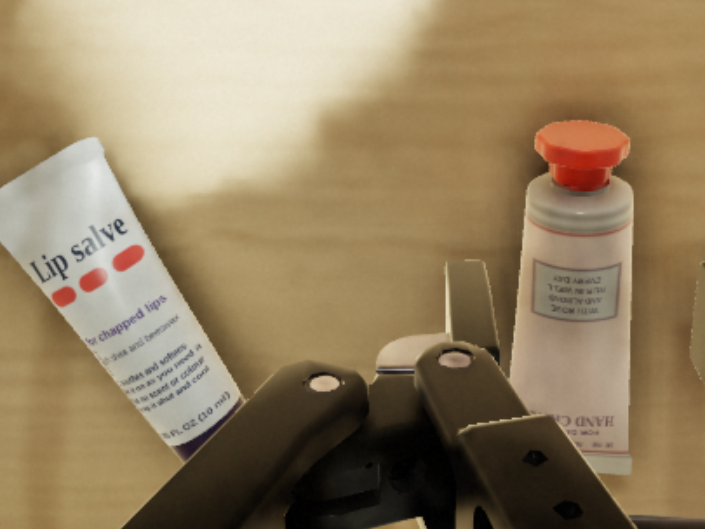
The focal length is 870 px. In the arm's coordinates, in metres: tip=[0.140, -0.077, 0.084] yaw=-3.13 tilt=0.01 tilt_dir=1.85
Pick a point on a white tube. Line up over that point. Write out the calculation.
White tube: pixel (75, 204)
Going straight down, the gripper lands at: (576, 278)
Gap right in the picture ≈ -0.101 m
Gap up in the picture ≈ 0.018 m
Picture right, in the arm's axes = (cos(yaw), sin(yaw)) = (cos(-3.13), sin(-3.13)) = (-1.000, -0.012)
Picture up, in the arm's axes = (-sin(yaw), cos(yaw)) = (0.012, -1.000)
Move = gap right × picture right + gap up × picture up = -0.101 × (-1.000, -0.012) + 0.018 × (0.012, -1.000) = (0.101, -0.017) m
Goal = tip + move = (0.140, -0.077) + (0.101, -0.017) = (0.241, -0.094) m
Length of the move = √(0.101² + (-0.017)²) = 0.102 m
Lined up to begin with (within 0.02 m)? 0.102 ≥ 0.02, so no
